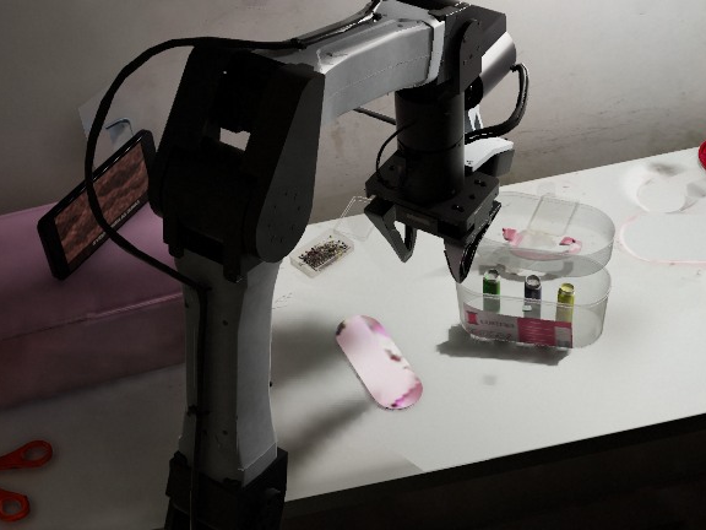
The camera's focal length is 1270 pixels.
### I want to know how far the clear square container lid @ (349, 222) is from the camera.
Estimated at 1378 mm.

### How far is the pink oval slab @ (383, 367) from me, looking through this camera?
1224 mm or so.

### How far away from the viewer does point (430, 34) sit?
934 mm.

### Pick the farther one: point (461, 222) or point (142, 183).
Point (142, 183).

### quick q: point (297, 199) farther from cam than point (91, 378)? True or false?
false

